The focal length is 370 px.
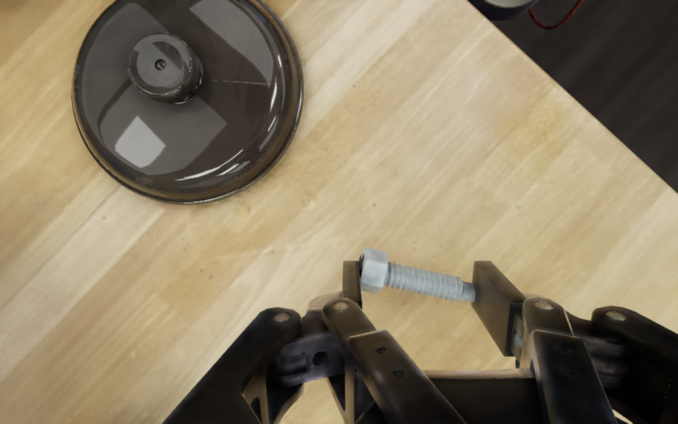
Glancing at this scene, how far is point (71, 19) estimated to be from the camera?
0.668ft

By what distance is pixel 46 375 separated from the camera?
0.196m

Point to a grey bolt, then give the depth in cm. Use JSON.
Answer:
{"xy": [378, 275], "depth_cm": 15.2}

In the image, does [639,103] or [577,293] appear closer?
[577,293]

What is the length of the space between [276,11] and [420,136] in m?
0.105

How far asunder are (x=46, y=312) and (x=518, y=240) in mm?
255

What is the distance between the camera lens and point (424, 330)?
0.643ft

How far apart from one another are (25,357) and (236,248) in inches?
4.96

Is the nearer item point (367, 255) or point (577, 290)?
point (367, 255)

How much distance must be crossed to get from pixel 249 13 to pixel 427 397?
0.619 ft

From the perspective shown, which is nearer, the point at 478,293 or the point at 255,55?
the point at 478,293

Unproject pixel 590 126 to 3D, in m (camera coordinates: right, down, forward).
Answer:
(0.136, -0.046, 0.199)

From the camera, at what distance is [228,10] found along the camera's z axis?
0.611 ft

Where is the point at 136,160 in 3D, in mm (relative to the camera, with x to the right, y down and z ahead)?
(-101, -26, 184)

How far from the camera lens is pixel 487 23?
202 millimetres

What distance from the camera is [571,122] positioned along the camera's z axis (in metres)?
0.200

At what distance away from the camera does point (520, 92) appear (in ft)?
0.657

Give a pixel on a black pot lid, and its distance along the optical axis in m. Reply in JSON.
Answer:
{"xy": [165, 101], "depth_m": 0.172}

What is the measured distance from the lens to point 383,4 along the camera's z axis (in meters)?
0.203
